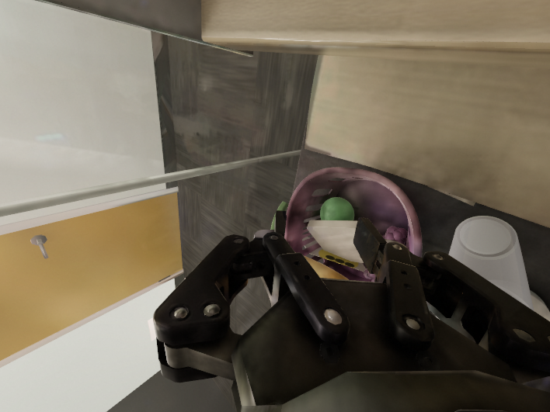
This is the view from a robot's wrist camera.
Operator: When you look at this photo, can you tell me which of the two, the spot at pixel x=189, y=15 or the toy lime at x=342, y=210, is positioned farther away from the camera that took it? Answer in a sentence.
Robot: Comparing how far the spot at pixel x=189, y=15 and the toy lime at x=342, y=210 are from the camera, the farther is the toy lime at x=342, y=210.
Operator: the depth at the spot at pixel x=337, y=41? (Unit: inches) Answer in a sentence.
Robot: The distance from the camera to the spot at pixel x=337, y=41 is 3.4in.
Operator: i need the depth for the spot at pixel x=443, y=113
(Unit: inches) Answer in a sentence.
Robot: The picture puts the spot at pixel x=443, y=113 at a depth of 9.4in.
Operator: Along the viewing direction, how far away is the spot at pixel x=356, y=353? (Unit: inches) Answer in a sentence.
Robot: The picture puts the spot at pixel x=356, y=353 at a depth of 2.6in.
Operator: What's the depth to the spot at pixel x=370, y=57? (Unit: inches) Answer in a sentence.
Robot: In this image, the depth of the spot at pixel x=370, y=57 is roughly 4.0in.
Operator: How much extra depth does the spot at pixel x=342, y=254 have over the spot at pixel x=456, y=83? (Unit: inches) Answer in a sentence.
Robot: The spot at pixel x=342, y=254 is more remote from the camera than the spot at pixel x=456, y=83 by 4.7in.
